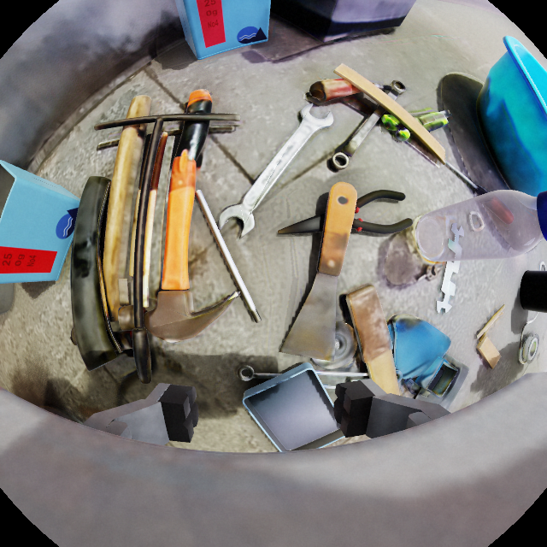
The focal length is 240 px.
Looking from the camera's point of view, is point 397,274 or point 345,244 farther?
point 397,274

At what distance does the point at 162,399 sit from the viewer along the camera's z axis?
2.69 inches

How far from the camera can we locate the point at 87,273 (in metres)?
0.203

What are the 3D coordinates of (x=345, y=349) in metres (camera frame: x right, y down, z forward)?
(0.081, 0.085, 0.250)

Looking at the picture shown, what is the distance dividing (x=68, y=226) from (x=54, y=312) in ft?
0.413

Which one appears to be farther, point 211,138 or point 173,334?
point 211,138

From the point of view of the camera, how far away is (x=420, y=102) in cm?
26.2

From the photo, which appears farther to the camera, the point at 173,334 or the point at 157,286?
the point at 157,286

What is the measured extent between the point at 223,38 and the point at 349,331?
1.378 ft

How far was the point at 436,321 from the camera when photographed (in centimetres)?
26.7

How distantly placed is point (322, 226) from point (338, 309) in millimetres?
92

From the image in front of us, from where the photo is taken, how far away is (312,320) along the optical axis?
24.4cm

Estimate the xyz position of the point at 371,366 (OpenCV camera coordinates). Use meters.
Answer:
(0.111, 0.106, 0.243)

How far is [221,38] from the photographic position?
0.688 feet

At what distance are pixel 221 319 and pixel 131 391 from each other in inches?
6.34

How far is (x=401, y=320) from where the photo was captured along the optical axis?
248 mm

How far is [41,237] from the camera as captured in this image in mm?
174
